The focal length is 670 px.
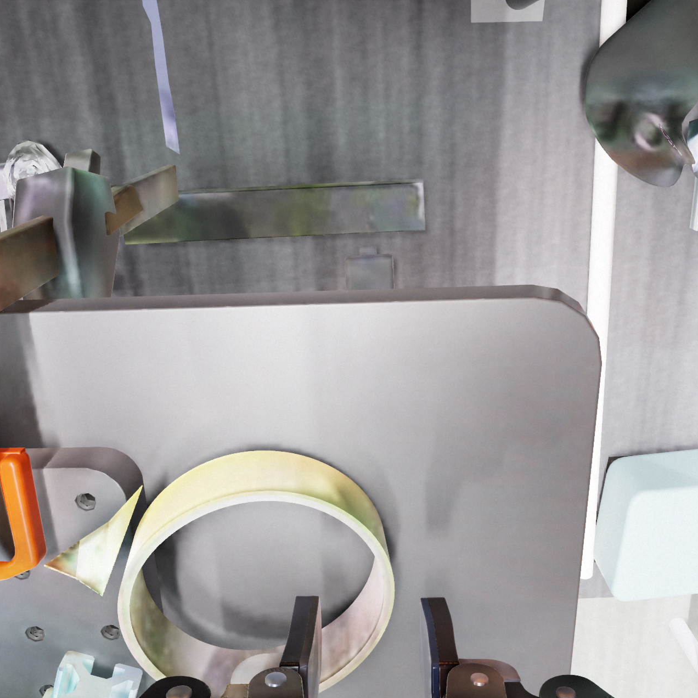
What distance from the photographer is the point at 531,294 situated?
0.20 meters

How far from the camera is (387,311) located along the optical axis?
0.647ft

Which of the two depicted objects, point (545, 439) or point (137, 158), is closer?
point (545, 439)

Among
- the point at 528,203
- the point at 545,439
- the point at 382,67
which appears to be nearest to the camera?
the point at 545,439

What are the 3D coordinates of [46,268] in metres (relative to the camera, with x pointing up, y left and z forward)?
(0.027, 0.103, 0.229)

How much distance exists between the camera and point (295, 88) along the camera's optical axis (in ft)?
3.16

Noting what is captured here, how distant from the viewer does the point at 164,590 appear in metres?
0.23

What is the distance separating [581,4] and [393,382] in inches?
36.27

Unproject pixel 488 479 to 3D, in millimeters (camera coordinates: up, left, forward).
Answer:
(-42, -45, 216)

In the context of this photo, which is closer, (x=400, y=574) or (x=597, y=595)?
(x=400, y=574)

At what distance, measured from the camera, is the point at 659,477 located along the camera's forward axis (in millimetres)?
1069

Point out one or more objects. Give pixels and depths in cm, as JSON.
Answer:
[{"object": "tape roll", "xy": [240, 479], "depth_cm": 19.1}]

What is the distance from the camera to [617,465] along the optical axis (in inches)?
44.30

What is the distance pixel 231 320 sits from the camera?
0.651 feet

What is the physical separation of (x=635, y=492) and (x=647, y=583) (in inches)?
6.75

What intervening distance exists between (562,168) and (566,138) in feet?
0.14

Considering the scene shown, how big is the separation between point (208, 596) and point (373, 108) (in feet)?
2.83

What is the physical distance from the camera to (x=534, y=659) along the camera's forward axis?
0.794 feet
